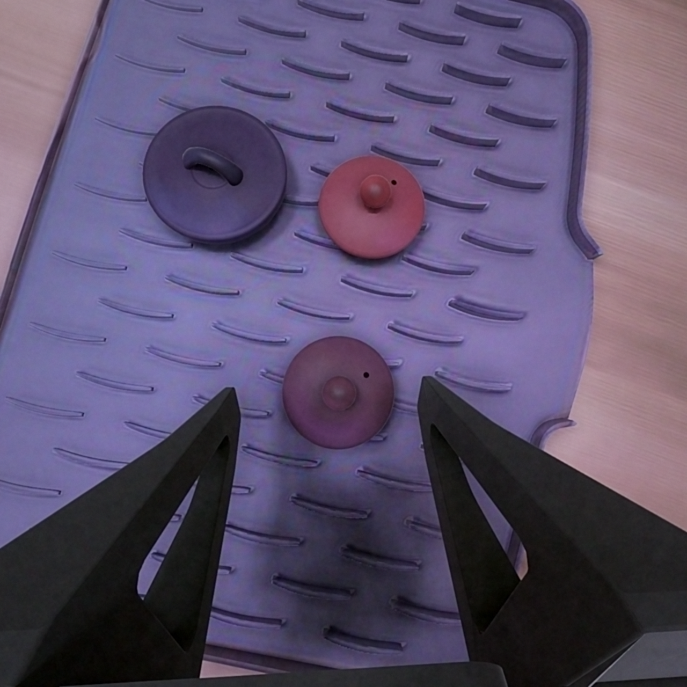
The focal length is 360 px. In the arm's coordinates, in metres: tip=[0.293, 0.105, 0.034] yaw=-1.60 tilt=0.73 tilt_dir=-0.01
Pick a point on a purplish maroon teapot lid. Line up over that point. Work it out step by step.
Purplish maroon teapot lid: pixel (353, 385)
Spot straight below the gripper: (329, 394)
Offset right in the image ≈ 0.009 m
Offset up in the image ≈ 0.003 m
Image right, in the arm's axes = (cos(yaw), sin(yaw)) = (cos(-1.60), sin(-1.60)) = (-0.029, -1.000)
Image up, in the arm's axes = (-sin(yaw), cos(yaw)) = (1.000, -0.029)
Move = offset right × image right + offset up × image up = 0.009 × (-0.029, -1.000) + 0.003 × (1.000, -0.029) = (0.003, -0.009) m
New position = tip + move = (0.293, 0.105) + (0.003, -0.009) = (0.296, 0.096) m
Distance to move = √(0.003² + (-0.009)²) = 0.009 m
Lined up before the move (within 0.02 m)? 0.009 < 0.02, so yes
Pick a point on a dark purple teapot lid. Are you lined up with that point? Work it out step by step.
Dark purple teapot lid: pixel (192, 178)
Spot straight below the gripper: (329, 394)
Offset right in the image ≈ -0.054 m
Offset up in the image ≈ 0.088 m
Image right, in the arm's axes = (cos(yaw), sin(yaw)) = (cos(-1.60), sin(-1.60)) = (-0.029, -1.000)
Image up, in the arm's axes = (-sin(yaw), cos(yaw)) = (1.000, -0.029)
Move = offset right × image right + offset up × image up = -0.054 × (-0.029, -1.000) + 0.088 × (1.000, -0.029) = (0.090, 0.051) m
New position = tip + move = (0.293, 0.105) + (0.090, 0.051) = (0.383, 0.156) m
Distance to move = √(0.090² + 0.051²) = 0.103 m
Lined up (within 0.02 m)? 0.103 ≥ 0.02, so no
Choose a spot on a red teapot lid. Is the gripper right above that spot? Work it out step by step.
Red teapot lid: pixel (355, 203)
Spot straight below the gripper: (329, 394)
Offset right in the image ≈ 0.013 m
Offset up in the image ≈ 0.077 m
Image right, in the arm's axes = (cos(yaw), sin(yaw)) = (cos(-1.60), sin(-1.60)) = (-0.029, -1.000)
Image up, in the arm's axes = (-sin(yaw), cos(yaw)) = (1.000, -0.029)
Move = offset right × image right + offset up × image up = 0.013 × (-0.029, -1.000) + 0.077 × (1.000, -0.029) = (0.077, -0.015) m
New position = tip + move = (0.293, 0.105) + (0.077, -0.015) = (0.370, 0.090) m
Distance to move = √(0.077² + (-0.015)²) = 0.078 m
Lined up (within 0.02 m)? 0.078 ≥ 0.02, so no
